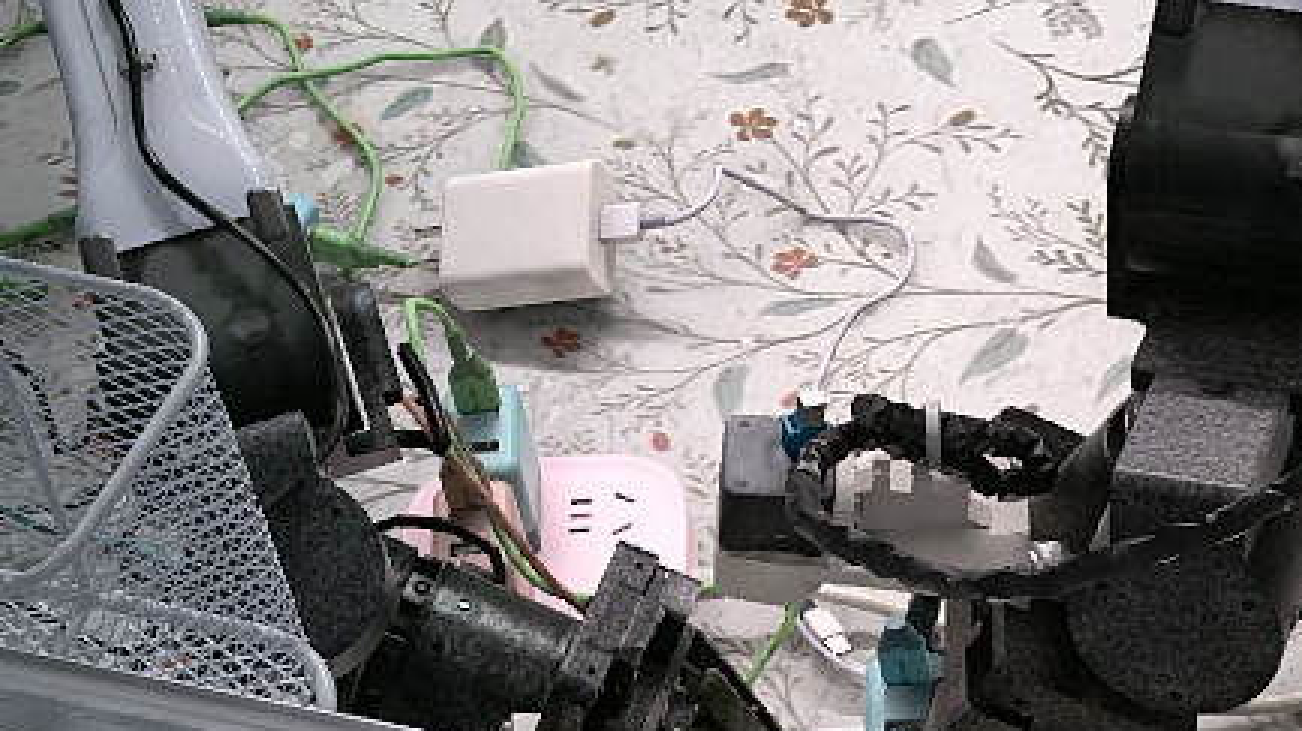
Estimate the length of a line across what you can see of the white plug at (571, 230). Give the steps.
Physical size ~ 8.2 cm
Opposite edges: (442, 245), (664, 220)
Size in the image = sqrt((664 - 442)**2 + (245 - 220)**2) = 223 px
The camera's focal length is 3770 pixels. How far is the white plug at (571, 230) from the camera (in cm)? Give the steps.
Distance from the camera = focal length * physical size / size in the image = 3770 * 8.2 / 223 = 138.6 cm
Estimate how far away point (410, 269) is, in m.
1.385
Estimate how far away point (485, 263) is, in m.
1.342
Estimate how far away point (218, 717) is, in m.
0.660
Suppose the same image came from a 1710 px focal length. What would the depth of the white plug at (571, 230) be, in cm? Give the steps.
Distance from the camera = focal length * physical size / size in the image = 1710 * 8.2 / 223 = 62.9 cm
